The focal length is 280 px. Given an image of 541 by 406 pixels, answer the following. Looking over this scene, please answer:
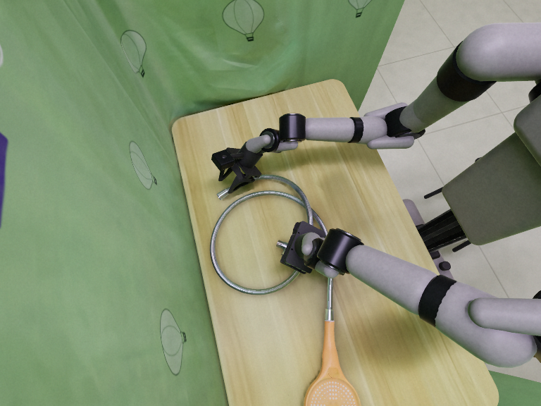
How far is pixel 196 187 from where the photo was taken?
871 millimetres

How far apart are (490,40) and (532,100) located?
0.128m

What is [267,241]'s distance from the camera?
806mm

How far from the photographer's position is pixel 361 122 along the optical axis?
0.694m

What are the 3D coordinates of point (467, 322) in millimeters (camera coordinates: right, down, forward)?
(213, 129, 308)

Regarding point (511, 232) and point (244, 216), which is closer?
point (511, 232)

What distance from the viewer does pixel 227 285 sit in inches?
30.13

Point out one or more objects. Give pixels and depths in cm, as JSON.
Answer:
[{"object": "silver metal shower hose", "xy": [296, 188], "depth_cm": 81.7}]

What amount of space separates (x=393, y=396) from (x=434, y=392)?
0.097 meters

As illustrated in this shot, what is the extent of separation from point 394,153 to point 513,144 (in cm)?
127.4

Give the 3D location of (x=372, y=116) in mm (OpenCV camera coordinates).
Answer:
(258, -218, 721)

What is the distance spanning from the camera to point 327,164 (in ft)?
2.916

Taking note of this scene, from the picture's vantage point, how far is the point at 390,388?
67.3 cm

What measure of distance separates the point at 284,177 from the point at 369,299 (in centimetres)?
41.8

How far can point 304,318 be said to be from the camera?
0.732 meters

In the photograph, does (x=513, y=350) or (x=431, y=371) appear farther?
(x=431, y=371)

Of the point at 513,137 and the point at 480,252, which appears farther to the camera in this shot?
the point at 480,252

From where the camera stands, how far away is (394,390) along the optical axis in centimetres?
67.1
